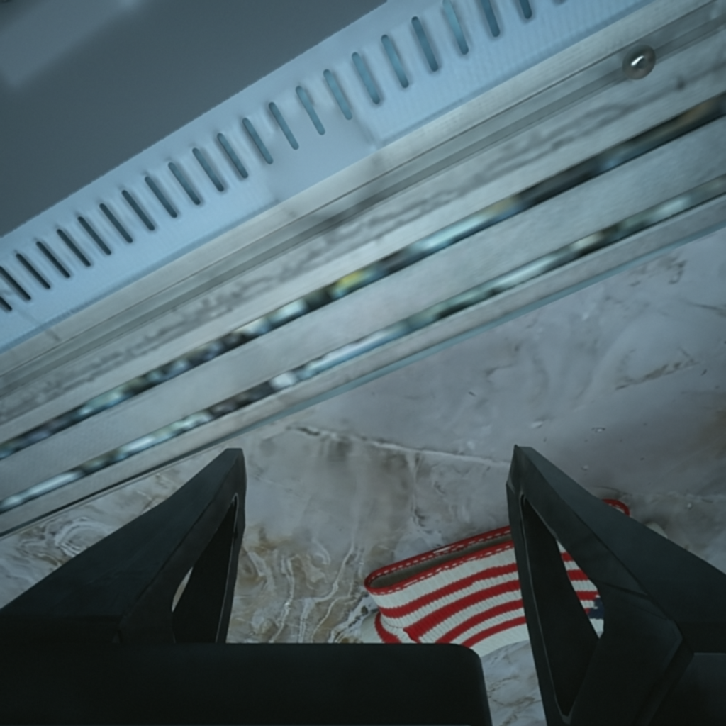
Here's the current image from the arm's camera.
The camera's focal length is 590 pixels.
### Find the depth of the spot at (x=574, y=258).
9.7 inches

### What's the z-distance of the spot at (x=634, y=484) from the camera?
12.3 inches

### Find the depth of the spot at (x=717, y=155).
8.6 inches

### How far does the spot at (x=365, y=627) lie from the point of view of this shot?
14.2 inches

### Tell me the distance between the spot at (x=365, y=627) and the spot at (x=208, y=671).
12.3 inches

### How far are the spot at (x=258, y=12) and the spot at (x=154, y=114) from each other?
1.9 inches

### Give an estimate of the distance between the spot at (x=717, y=155) and the spot at (x=574, y=258).
2.4 inches

### Need depth of the spot at (x=258, y=12) from the camera.
7.4 inches

